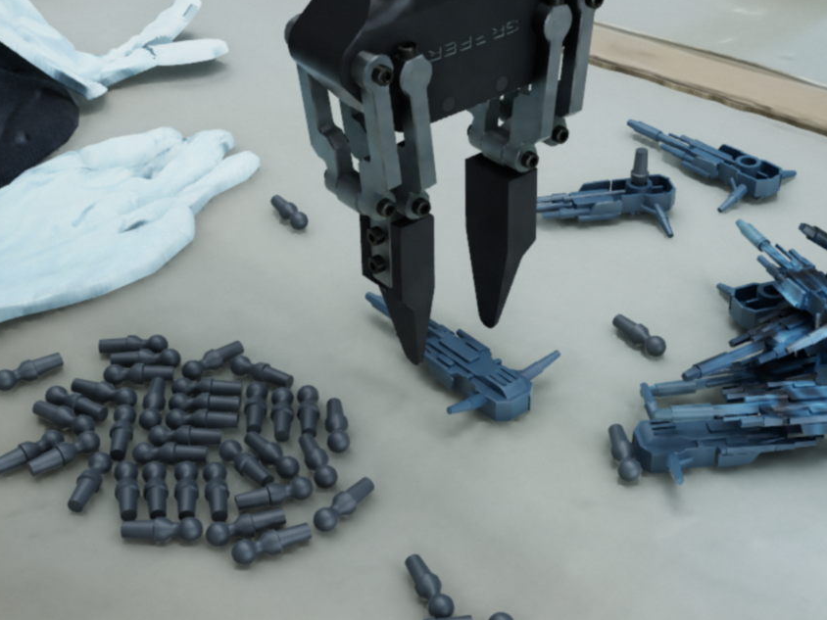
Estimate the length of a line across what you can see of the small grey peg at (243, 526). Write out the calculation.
Physical size ≈ 2.3 cm
Edge pixels: (205, 538), (285, 515)
Apparent size = sqrt((285 - 205)^2 + (538 - 515)^2) = 83 px
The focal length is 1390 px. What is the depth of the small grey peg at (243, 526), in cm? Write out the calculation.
Depth = focal length * physical size / apparent size = 1390 * 2.3 / 83 = 38.5 cm
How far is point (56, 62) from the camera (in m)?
0.613
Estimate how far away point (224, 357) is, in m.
0.465
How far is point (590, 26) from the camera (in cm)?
40.7
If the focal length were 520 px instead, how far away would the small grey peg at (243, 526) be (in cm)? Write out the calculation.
Depth = focal length * physical size / apparent size = 520 * 2.3 / 83 = 14.4 cm
